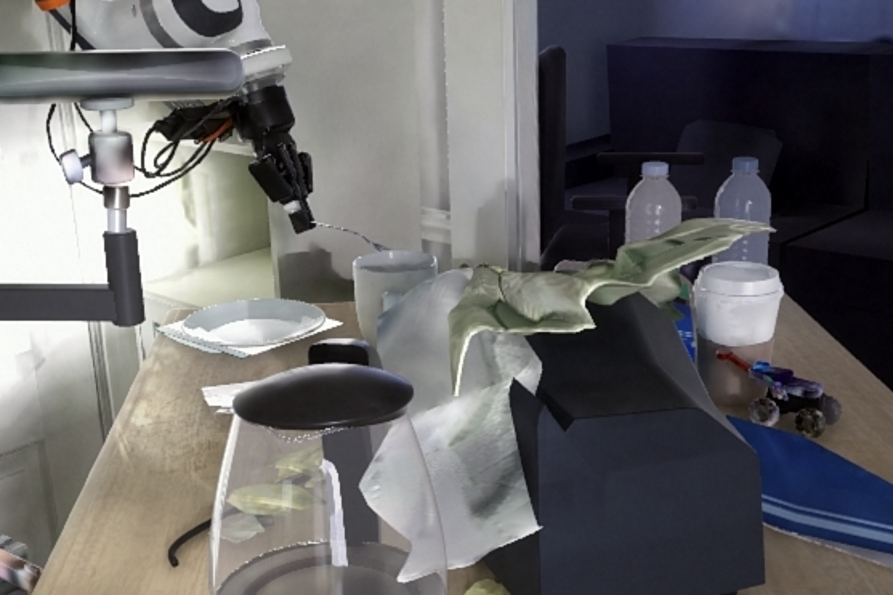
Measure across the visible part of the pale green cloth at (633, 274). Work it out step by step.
Real span ≈ 23.4 cm
Edge pixels: (449, 337), (773, 227)
Span in the image = sqrt((773 - 449)^2 + (337 - 227)^2) = 342 px
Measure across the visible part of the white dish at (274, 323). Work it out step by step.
Real span ≈ 17.2 cm
Edge pixels: (181, 330), (325, 315)
Span in the image = sqrt((325 - 181)^2 + (330 - 315)^2) = 145 px
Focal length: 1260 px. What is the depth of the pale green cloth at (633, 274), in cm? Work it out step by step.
Distance from the camera = focal length * real span / span in the image = 1260 * 23.4 / 342 = 86.2 cm
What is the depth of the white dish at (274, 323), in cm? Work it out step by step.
Distance from the camera = focal length * real span / span in the image = 1260 * 17.2 / 145 = 149.5 cm
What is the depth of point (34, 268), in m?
2.073
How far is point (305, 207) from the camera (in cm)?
153.5
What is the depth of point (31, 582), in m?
1.016
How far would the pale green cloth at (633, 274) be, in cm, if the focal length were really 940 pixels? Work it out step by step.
Distance from the camera = focal length * real span / span in the image = 940 * 23.4 / 342 = 64.3 cm
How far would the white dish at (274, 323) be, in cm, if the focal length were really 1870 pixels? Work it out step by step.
Distance from the camera = focal length * real span / span in the image = 1870 * 17.2 / 145 = 221.8 cm
